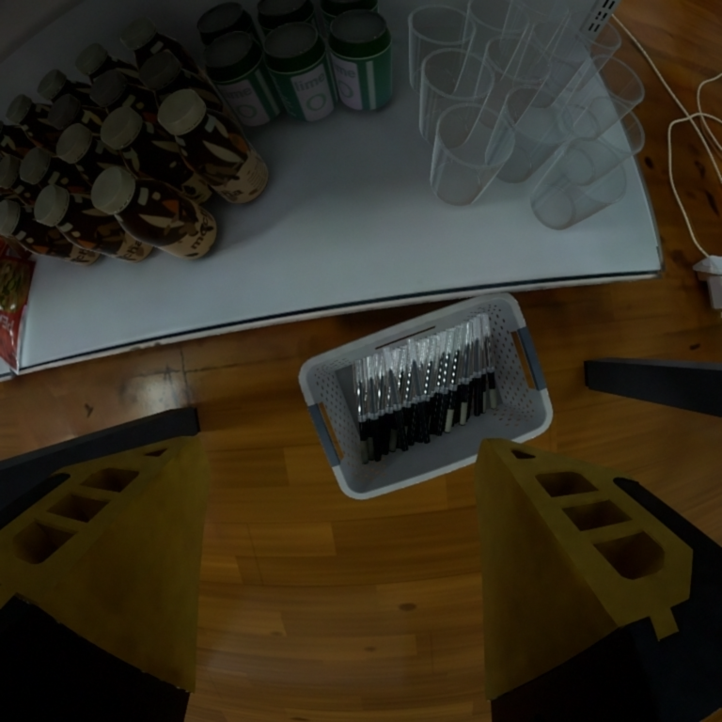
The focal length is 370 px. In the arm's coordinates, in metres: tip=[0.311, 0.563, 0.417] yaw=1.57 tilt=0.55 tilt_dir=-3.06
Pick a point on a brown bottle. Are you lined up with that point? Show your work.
Brown bottle: at (222, 164)
Going straight down, the gripper lands at: (372, 368)
Error right in the picture ≈ -0.121 m
Error up in the picture ≈ 0.183 m
Picture right, in the arm's axes = (cos(yaw), sin(yaw)) = (cos(1.57), sin(1.57)) = (0.001, 1.000)
Picture up, in the arm's axes = (-sin(yaw), cos(yaw)) = (-1.000, 0.001)
Move = error right * picture right + error up * picture up = -0.121 * (0.001, 1.000) + 0.183 * (-1.000, 0.001) = (-0.183, -0.121) m
Goal = tip + move = (0.311, 0.563) + (-0.183, -0.121) = (0.128, 0.442) m
Distance to move = sqrt((-0.183)^2 + (-0.121)^2) = 0.219 m
Lined up (within 0.02 m)? 0.219 >= 0.02, so no
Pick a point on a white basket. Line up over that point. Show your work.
White basket: at (429, 460)
Going straight down, the gripper lands at: (372, 368)
Error right in the picture ≈ 0.065 m
Error up in the picture ≈ -0.102 m
Picture right, in the arm's axes = (cos(yaw), sin(yaw)) = (cos(1.57), sin(1.57)) = (0.001, 1.000)
Picture up, in the arm's axes = (-sin(yaw), cos(yaw)) = (-1.000, 0.001)
Move = error right * picture right + error up * picture up = 0.065 * (0.001, 1.000) + (-0.102) * (-1.000, 0.001) = (0.102, 0.065) m
Goal = tip + move = (0.311, 0.563) + (0.102, 0.065) = (0.413, 0.628) m
Distance to move = sqrt(0.102^2 + 0.065^2) = 0.121 m
Lined up to begin with (within 0.02 m)? 0.121 >= 0.02, so no
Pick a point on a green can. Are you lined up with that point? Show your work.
Green can: at (234, 76)
Going straight down, the gripper lands at: (372, 368)
Error right in the picture ≈ -0.119 m
Error up in the picture ≈ 0.278 m
Picture right, in the arm's axes = (cos(yaw), sin(yaw)) = (cos(1.57), sin(1.57)) = (0.001, 1.000)
Picture up, in the arm's axes = (-sin(yaw), cos(yaw)) = (-1.000, 0.001)
Move = error right * picture right + error up * picture up = -0.119 * (0.001, 1.000) + 0.278 * (-1.000, 0.001) = (-0.278, -0.119) m
Goal = tip + move = (0.311, 0.563) + (-0.278, -0.119) = (0.033, 0.444) m
Distance to move = sqrt((-0.278)^2 + (-0.119)^2) = 0.302 m
Lined up (within 0.02 m)? 0.302 >= 0.02, so no
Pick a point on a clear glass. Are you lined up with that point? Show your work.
Clear glass: at (457, 156)
Going straight down, the gripper lands at: (372, 368)
Error right in the picture ≈ 0.092 m
Error up in the picture ≈ 0.223 m
Picture right, in the arm's axes = (cos(yaw), sin(yaw)) = (cos(1.57), sin(1.57)) = (0.001, 1.000)
Picture up, in the arm's axes = (-sin(yaw), cos(yaw)) = (-1.000, 0.001)
Move = error right * picture right + error up * picture up = 0.092 * (0.001, 1.000) + 0.223 * (-1.000, 0.001) = (-0.223, 0.092) m
Goal = tip + move = (0.311, 0.563) + (-0.223, 0.092) = (0.088, 0.655) m
Distance to move = sqrt((-0.223)^2 + 0.092^2) = 0.241 m
Lined up (within 0.02 m)? 0.241 >= 0.02, so no
